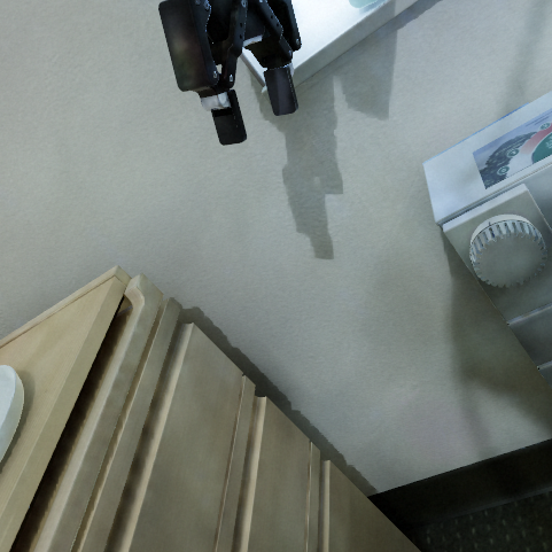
> How far away does pixel (123,334) sit from the point where this was shot?
24 inches.
> Less than 37 inches from the camera: is that where pixel (498,20) is?
Yes.
> Distance of pixel (429,236) from the lens?
29 inches.
> What's the front-to-back distance from pixel (489,236) to pixel (463,114), relative to the camera?
4 inches.
